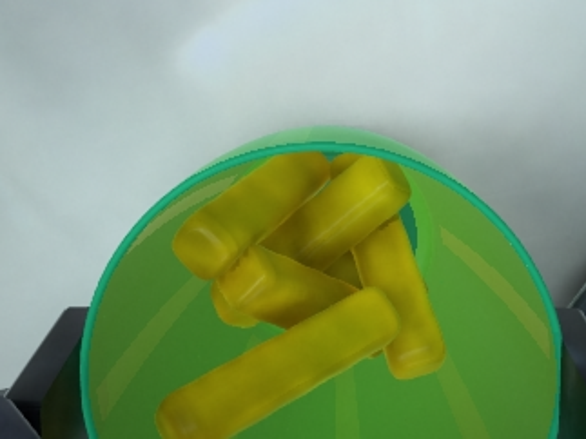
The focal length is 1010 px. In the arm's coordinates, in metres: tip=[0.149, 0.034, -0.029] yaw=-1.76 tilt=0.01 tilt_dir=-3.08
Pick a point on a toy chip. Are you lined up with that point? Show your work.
Toy chip: pixel (285, 176)
Where the gripper would land: (324, 334)
Error right in the picture ≈ -0.009 m
Error up in the picture ≈ 0.024 m
Picture right, in the arm's axes = (cos(yaw), sin(yaw)) = (cos(-1.76), sin(-1.76)) = (-0.188, -0.982)
Picture up, in the arm's axes = (-sin(yaw), cos(yaw)) = (0.982, -0.188)
Move = error right * picture right + error up * picture up = -0.009 * (-0.188, -0.982) + 0.024 * (0.982, -0.188) = (0.025, 0.004) m
Goal = tip + move = (0.149, 0.034) + (0.025, 0.004) = (0.174, 0.038) m
Distance to move = sqrt(0.025^2 + 0.004^2) = 0.025 m
Lined up (within 0.02 m)? 0.025 >= 0.02, so no
